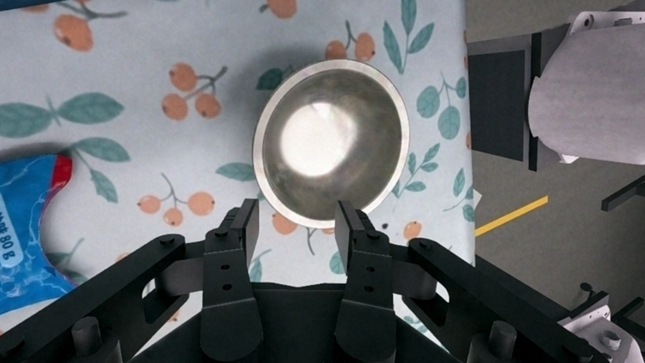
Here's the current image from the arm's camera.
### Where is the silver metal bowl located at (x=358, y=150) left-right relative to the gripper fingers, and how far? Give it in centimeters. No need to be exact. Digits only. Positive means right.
6

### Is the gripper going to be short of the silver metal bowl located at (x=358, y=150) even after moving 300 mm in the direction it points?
No.

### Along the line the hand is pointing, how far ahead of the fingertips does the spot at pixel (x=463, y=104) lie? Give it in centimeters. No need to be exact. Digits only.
18

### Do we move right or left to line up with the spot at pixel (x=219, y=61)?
left

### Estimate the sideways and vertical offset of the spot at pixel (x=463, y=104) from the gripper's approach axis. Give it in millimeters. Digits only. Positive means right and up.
(182, 50)

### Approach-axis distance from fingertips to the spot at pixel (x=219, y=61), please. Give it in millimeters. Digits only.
99

